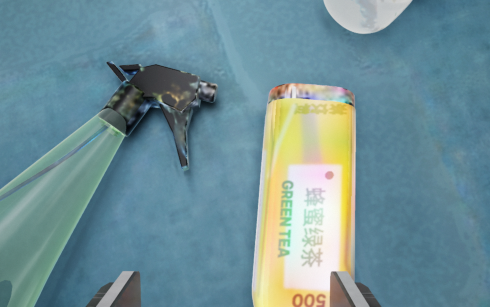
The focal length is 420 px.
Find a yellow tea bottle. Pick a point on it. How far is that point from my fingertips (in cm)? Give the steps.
Where the fingertips would meet: at (235, 286), depth ≈ 19.4 cm
Yellow tea bottle: at (307, 163), depth ≈ 26.4 cm
Forward = object depth − fingertip depth = 26.4 − 19.4 = 7.0 cm
Right of the fingertips ≈ 4.4 cm
Down from the fingertips ≈ -5.5 cm
Total distance = √(forward² + right² + down²) = √(7.0² + 4.4² + (-5.5)²) = 9.9 cm
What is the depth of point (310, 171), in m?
0.263
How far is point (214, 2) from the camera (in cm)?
36.4
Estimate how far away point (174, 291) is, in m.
0.306
